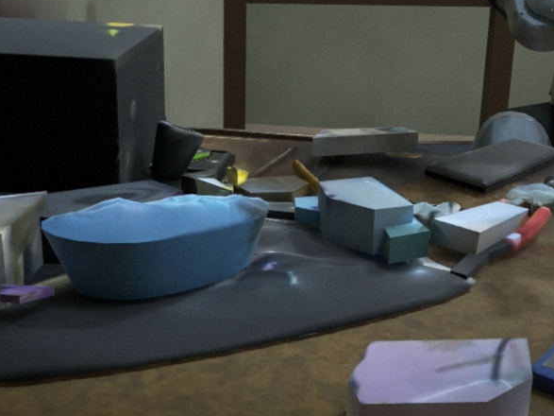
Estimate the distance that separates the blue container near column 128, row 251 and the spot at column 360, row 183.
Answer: approx. 230 mm
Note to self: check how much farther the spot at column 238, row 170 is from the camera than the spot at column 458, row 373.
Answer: approx. 360 mm
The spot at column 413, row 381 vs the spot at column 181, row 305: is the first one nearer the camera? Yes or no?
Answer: yes
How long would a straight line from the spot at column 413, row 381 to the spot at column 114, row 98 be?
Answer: approx. 434 mm
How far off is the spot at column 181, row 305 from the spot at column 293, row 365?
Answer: approx. 100 mm
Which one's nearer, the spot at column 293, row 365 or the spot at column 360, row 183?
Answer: the spot at column 293, row 365
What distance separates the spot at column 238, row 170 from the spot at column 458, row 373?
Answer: approx. 405 mm
